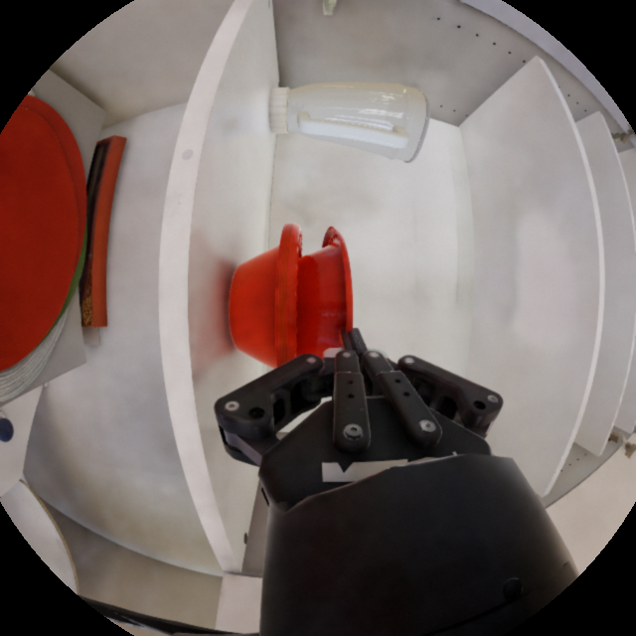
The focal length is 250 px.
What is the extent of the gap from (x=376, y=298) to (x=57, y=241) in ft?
1.916

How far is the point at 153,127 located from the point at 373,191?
19.67 inches

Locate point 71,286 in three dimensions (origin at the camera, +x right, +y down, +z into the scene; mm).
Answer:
(-462, -59, 310)

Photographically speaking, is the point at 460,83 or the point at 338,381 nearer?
the point at 338,381

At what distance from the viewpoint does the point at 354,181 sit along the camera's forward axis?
1.301 feet

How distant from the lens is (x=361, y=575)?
0.073ft

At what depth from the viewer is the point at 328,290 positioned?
0.587 feet

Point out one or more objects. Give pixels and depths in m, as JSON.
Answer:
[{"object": "round woven place mat", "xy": [46, 346], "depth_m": 0.249}, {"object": "green place mat", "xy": [78, 277], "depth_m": 0.327}, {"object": "red place mat", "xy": [81, 212], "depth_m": 0.307}, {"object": "blender jar", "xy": [401, 119], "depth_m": 0.258}]

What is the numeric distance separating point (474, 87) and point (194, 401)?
599 mm

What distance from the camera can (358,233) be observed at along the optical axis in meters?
0.407

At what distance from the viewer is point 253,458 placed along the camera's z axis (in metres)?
0.081

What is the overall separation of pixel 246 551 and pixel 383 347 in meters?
0.370

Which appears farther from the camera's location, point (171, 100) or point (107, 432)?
point (107, 432)

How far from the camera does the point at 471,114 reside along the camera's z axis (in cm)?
33.6

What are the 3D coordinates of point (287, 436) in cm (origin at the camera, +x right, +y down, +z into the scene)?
(-1.0, 4.0, 7.8)

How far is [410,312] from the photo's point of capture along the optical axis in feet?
1.404

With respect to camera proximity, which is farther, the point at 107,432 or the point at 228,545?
the point at 107,432

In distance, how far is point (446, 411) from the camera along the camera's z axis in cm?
11.2
